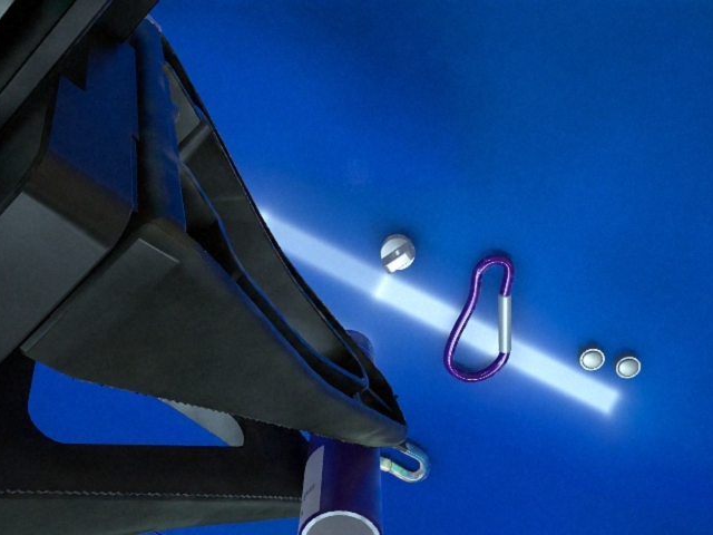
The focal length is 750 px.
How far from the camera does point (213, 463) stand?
11.4cm

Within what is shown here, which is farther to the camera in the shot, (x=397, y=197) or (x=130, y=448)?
(x=397, y=197)

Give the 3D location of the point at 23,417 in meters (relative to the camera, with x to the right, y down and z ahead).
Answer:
(-0.042, 0.019, 0.093)

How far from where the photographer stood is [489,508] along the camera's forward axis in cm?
28.2

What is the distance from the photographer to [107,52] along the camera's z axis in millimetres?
91

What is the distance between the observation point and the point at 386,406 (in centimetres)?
13.3

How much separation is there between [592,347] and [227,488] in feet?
0.56

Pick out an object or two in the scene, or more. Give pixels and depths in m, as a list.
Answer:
- silver end cap (397, 259): 0.232 m
- purple carabiner clip (482, 262): 0.242 m

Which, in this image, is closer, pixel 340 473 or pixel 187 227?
pixel 187 227

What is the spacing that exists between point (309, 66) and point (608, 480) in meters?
0.18

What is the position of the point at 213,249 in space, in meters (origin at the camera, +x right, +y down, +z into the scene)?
(-0.016, -0.002, 0.083)

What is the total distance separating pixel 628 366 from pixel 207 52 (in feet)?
0.56

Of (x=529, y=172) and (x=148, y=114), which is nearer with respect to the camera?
(x=148, y=114)

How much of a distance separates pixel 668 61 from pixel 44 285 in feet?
0.68

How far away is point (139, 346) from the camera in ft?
0.24

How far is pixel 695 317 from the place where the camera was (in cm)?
25.2

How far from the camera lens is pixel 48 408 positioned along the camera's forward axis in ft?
0.88

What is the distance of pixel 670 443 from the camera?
0.27 m
